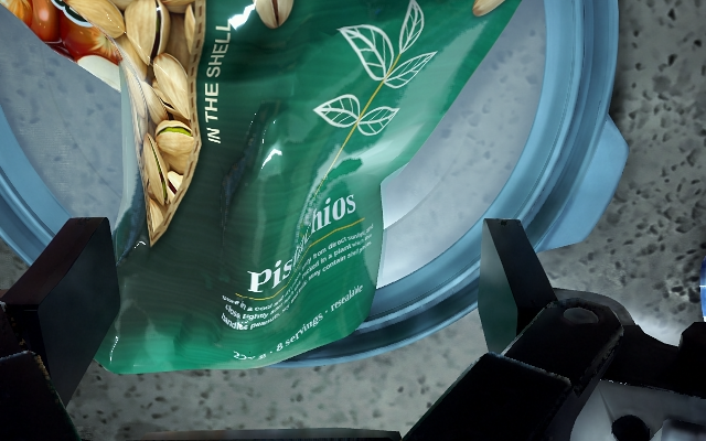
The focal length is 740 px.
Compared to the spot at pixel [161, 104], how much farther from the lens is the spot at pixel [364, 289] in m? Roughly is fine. 0.06 metres
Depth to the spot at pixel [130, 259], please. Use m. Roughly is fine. 0.23 metres
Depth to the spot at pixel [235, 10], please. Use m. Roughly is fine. 0.19 metres
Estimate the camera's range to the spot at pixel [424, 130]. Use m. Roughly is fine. 0.24 metres
